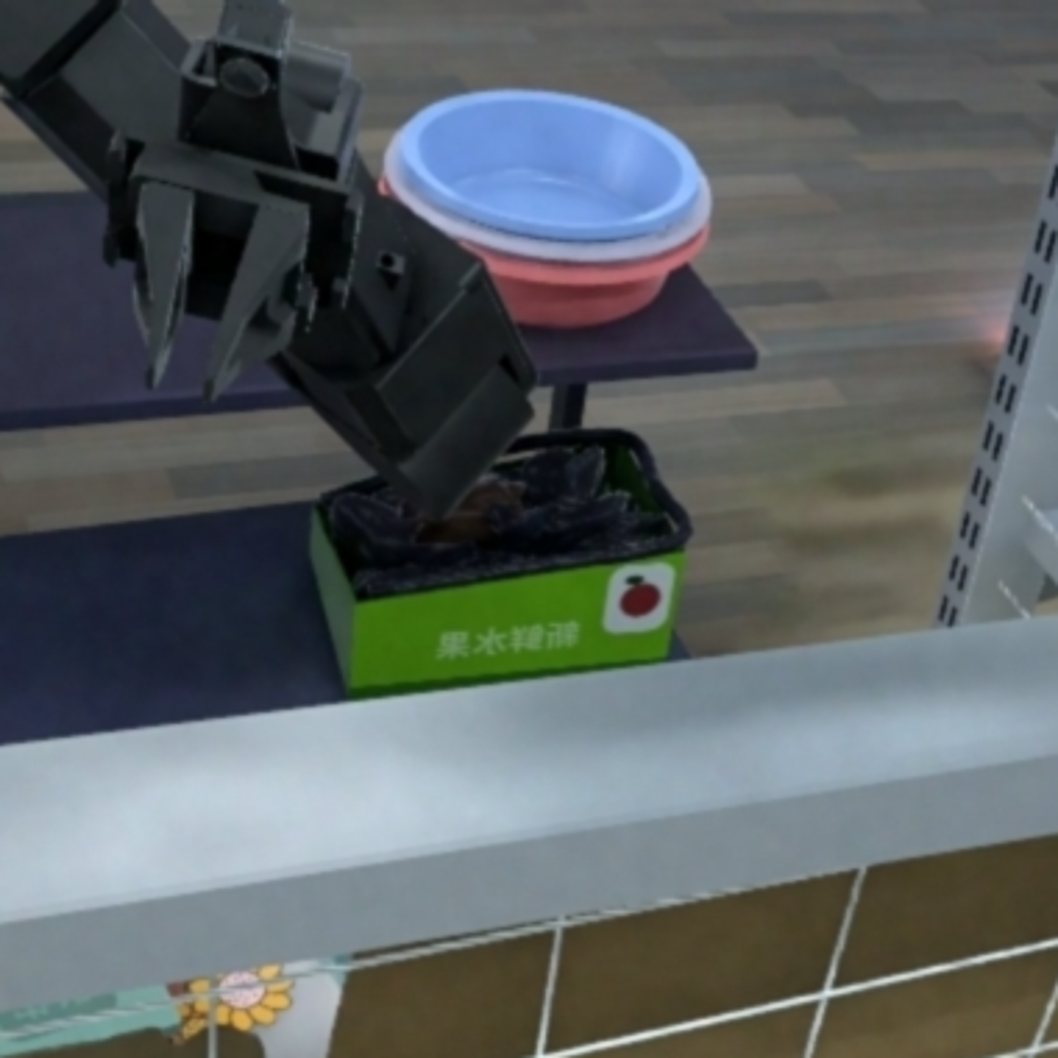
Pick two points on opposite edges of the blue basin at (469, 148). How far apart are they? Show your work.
True size ≈ 34.4 cm
Edges: (398, 145), (701, 188)
Apparent size = √((701 - 398)² + (188 - 145)²) = 306 px
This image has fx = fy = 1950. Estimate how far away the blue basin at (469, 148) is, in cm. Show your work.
Depth = focal length × true size / apparent size = 1950 × 34.4 / 306 = 219.2 cm
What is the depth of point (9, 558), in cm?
249.5
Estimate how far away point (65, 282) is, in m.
2.136
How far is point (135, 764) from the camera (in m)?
0.536
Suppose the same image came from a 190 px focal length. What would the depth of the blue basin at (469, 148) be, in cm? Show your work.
Depth = focal length × true size / apparent size = 190 × 34.4 / 306 = 21.4 cm
